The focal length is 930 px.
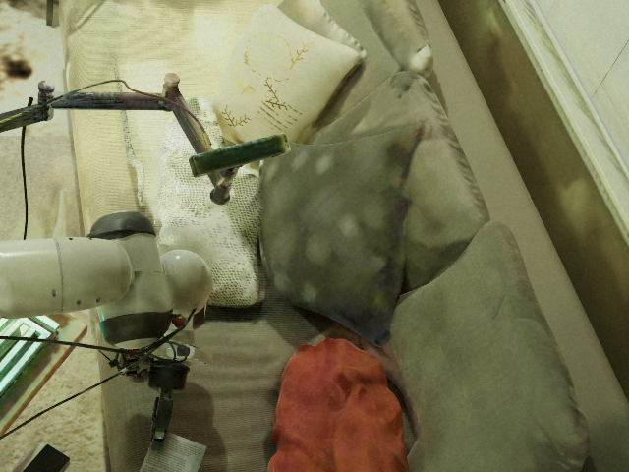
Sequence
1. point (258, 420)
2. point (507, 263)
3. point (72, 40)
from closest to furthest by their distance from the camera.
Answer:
point (507, 263), point (258, 420), point (72, 40)

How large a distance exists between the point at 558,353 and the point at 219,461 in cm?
73.8

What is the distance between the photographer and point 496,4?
266.1cm

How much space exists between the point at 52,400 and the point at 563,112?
1492mm

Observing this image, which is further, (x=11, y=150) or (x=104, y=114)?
(x=11, y=150)

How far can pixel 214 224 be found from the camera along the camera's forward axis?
219.1 cm

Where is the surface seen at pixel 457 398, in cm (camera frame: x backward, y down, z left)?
(-193.8, 33.8, -29.7)

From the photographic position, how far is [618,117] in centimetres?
218.2

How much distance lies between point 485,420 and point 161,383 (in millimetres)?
654

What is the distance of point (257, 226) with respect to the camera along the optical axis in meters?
2.33

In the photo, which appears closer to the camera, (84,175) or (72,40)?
(84,175)

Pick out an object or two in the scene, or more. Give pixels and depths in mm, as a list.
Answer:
- dark spotted pillow (352,231): 2159 mm
- cream decorated pillow (258,74): 2438 mm

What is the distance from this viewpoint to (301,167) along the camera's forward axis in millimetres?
2300

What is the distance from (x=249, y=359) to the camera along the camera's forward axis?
7.047ft

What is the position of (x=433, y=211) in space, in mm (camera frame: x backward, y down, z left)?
(-2077, -54, -266)

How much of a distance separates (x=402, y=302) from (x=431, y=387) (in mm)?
211

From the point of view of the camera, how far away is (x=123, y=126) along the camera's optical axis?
253.7 cm

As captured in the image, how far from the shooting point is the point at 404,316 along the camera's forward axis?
81.79 inches
